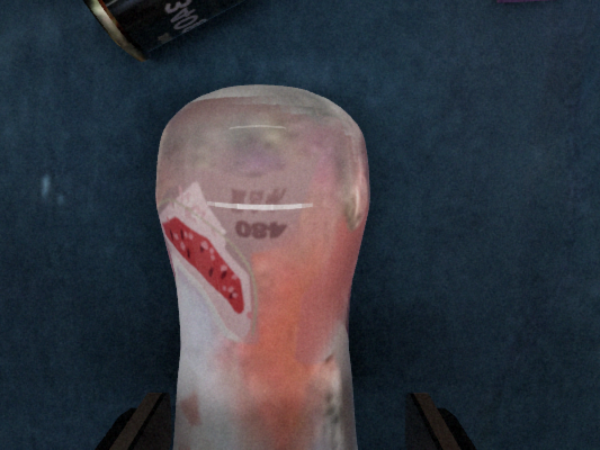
### Find the distance between the spot at 545,419 and the camera. Report lengths in centimetres. Number only.
19.0

### Out of the spot at 347,277 and the spot at 290,198, which is closer in?
spot at 290,198

### please estimate depth for the spot at 114,25
Report lengths in centimetres. Number only.
11.9

### What's the z-distance of the spot at 599,429 from the camera in centimetres? Number only.
19.2

### please estimate depth for the spot at 466,204
Report lengths in centimetres. Number only.
17.5

### So how far away from us is the spot at 139,27 in this picture in centimetres? Number only.
12.6

### What's the length of the vector from the spot at 545,419 to the spot at 599,429 in centimetres? Number only.
2.7

### how far is the spot at 466,204 from the spot at 114,25 in real life
Report lengths in centimetres. Number only.
14.5

